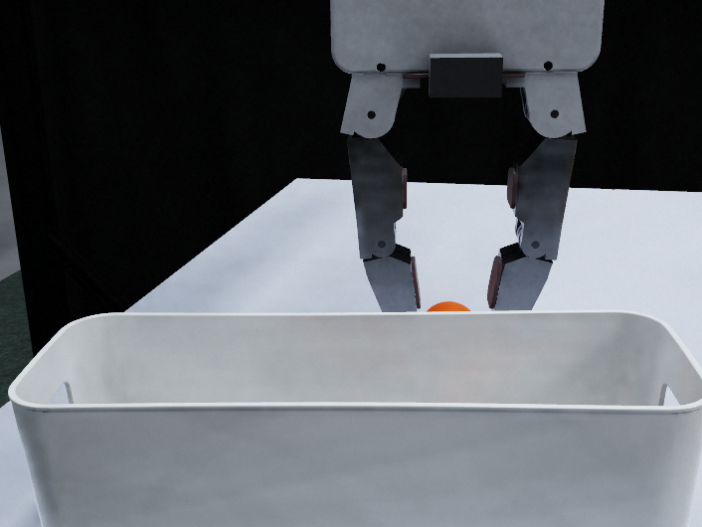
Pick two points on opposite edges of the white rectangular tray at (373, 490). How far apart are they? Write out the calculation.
Actual span ≈ 26.2 cm
Edges: (19, 437), (701, 455)
Span in pixels = sqrt((701 - 19)^2 + (455 - 437)^2) = 682 px
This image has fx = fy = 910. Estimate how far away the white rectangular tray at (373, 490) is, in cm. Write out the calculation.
Distance from the camera = focal length * actual span / span in pixels = 910 * 26.2 / 682 = 35.0 cm
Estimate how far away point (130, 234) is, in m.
2.14
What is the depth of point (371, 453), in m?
0.35
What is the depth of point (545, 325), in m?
0.43
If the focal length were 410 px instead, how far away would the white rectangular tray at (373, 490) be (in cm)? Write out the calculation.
Distance from the camera = focal length * actual span / span in pixels = 410 * 26.2 / 682 = 15.8 cm
